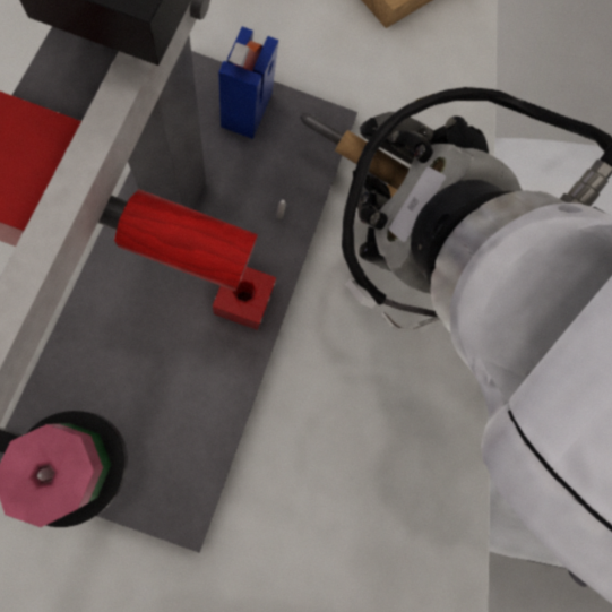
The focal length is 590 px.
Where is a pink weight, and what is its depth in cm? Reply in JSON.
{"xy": [74, 491], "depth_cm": 26.3}
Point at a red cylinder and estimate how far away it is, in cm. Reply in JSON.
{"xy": [181, 238], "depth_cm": 19.5}
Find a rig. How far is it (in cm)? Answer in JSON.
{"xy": [96, 369], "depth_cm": 38.1}
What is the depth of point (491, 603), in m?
1.01
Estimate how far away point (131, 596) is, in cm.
35.6
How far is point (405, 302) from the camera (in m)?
0.43
